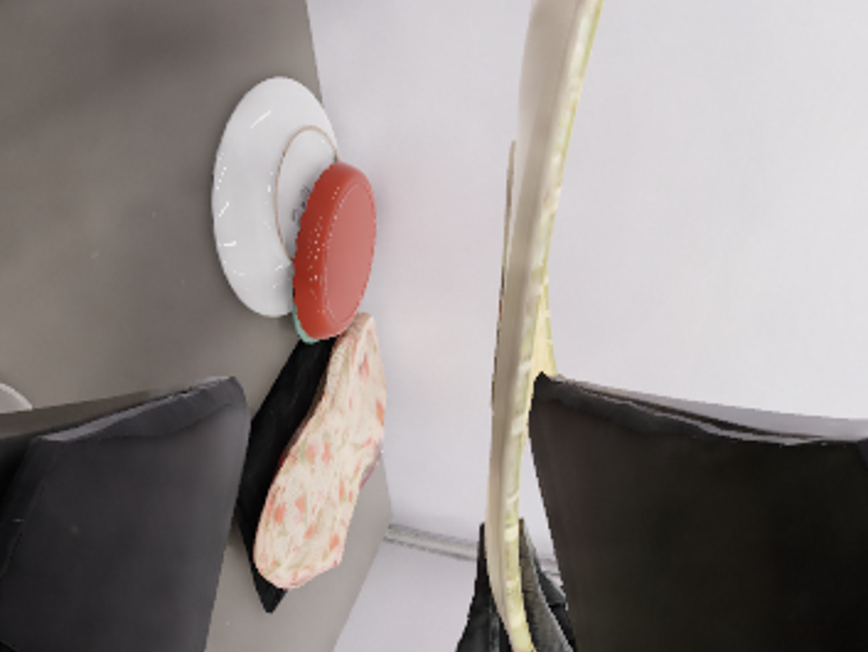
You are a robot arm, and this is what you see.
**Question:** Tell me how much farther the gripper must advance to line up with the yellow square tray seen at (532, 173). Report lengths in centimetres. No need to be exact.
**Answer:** Approx. 3 centimetres.

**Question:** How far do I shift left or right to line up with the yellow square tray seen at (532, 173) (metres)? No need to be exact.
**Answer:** Right: 0.03 metres.

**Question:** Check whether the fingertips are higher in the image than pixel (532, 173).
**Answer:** No.

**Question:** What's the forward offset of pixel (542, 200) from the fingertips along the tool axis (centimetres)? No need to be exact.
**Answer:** Approx. 2 centimetres.

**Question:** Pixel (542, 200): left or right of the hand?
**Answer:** Right.

